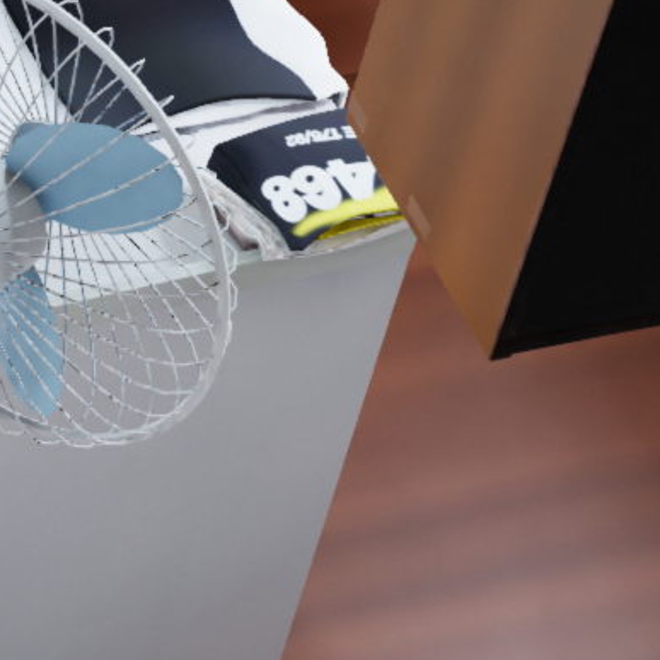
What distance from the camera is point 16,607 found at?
4.685m

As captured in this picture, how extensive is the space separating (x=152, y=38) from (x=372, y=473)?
85.8 centimetres

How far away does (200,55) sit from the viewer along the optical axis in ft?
15.178

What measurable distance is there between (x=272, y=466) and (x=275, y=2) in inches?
16.20

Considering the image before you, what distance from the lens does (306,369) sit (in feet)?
15.167

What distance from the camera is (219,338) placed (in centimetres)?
392.3

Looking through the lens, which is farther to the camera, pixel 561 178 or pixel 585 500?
pixel 585 500

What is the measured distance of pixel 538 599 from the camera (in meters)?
5.291

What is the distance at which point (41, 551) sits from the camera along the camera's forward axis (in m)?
4.639

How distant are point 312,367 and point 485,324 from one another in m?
0.953

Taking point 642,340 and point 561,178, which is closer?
point 561,178

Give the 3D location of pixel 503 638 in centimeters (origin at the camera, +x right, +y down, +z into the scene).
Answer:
(17.2, 30.5, 524.6)

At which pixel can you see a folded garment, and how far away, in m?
[311,249], 4.450 m

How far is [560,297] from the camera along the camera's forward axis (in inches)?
144.25

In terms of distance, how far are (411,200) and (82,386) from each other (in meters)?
0.793

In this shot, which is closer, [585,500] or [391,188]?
[391,188]

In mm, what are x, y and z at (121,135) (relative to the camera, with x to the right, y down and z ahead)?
(-150, -141, 3834)

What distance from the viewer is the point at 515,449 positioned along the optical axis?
5.427 meters
